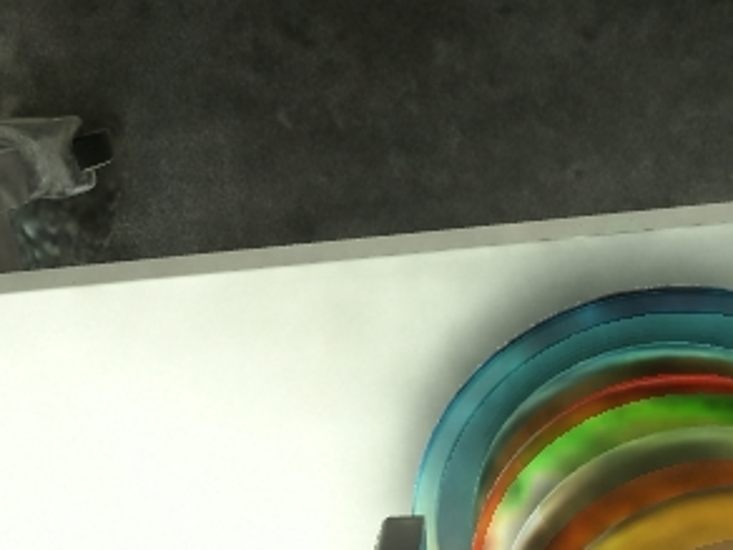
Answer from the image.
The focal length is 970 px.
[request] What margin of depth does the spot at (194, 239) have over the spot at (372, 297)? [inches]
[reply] ~32.7 inches
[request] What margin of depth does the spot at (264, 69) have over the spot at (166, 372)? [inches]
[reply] ~30.3 inches
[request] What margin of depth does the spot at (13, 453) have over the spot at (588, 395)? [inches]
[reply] ~1.6 inches
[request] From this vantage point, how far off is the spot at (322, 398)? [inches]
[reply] ~7.7 inches
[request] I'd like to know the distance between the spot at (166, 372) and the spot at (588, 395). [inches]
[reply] ~3.3 inches
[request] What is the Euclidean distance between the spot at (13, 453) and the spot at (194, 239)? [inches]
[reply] ~32.4 inches
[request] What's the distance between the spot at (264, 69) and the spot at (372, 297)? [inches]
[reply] ~31.8 inches
